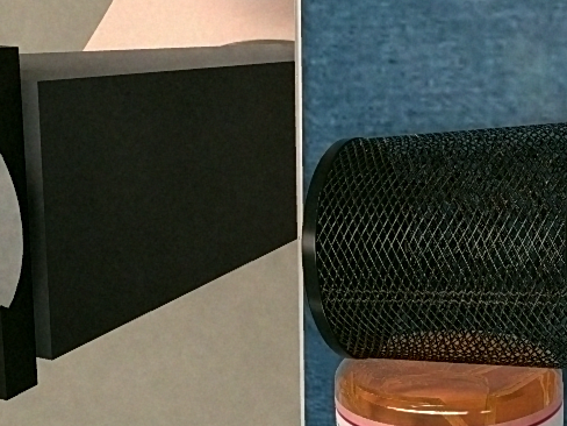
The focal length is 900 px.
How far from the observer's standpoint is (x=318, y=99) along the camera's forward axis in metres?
0.379

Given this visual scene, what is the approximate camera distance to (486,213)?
0.356 metres

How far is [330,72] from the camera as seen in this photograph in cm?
37.4

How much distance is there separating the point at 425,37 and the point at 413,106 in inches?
1.07

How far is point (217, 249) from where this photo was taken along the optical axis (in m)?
0.615

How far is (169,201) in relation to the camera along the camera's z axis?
0.555m

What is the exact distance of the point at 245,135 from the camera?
63.1 centimetres

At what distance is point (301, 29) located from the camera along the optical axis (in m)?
0.379

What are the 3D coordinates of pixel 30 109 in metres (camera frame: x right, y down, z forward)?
(-0.119, -0.048, 0.449)

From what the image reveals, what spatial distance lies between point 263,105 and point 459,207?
385 millimetres

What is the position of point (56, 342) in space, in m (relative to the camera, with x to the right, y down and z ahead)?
(-0.115, 0.067, 0.476)

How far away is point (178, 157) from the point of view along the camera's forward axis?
559 millimetres

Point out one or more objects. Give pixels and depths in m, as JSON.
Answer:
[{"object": "black mesh pencil cup", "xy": [364, 297], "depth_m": 0.335}]
